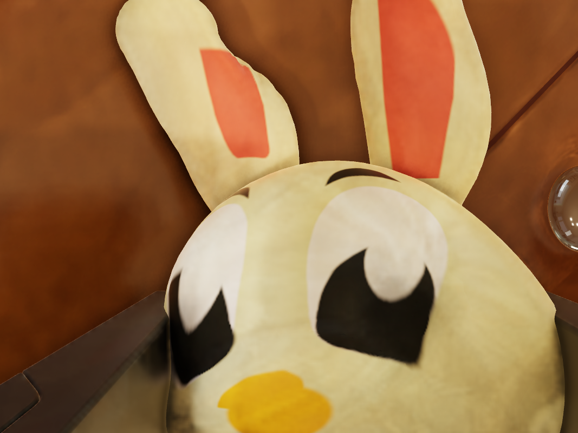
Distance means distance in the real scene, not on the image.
distance from point (163, 409) to point (233, 251) is roughly twenty-three millimetres
distance from point (339, 346) to point (182, 388) is roughly twenty-three millimetres
distance from point (456, 308) to point (501, 248) is roughly seventeen millimetres
The distance between the camera and point (447, 146) comes out to one hundred five millimetres.
